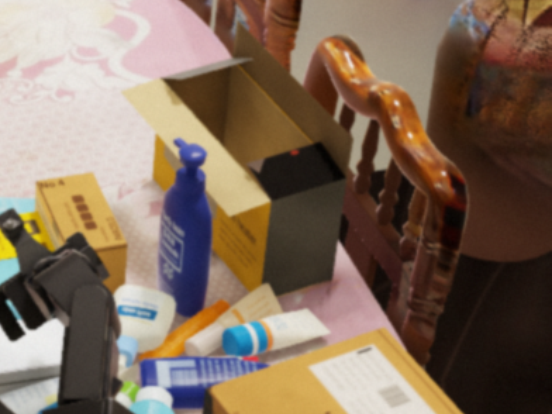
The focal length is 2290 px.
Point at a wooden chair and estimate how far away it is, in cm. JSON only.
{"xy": [448, 209], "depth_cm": 294.5}
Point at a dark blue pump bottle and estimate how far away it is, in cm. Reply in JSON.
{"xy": [190, 285], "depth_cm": 298.2}
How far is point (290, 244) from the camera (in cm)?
301.7
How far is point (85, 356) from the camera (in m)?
2.580
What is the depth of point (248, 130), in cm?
320.5
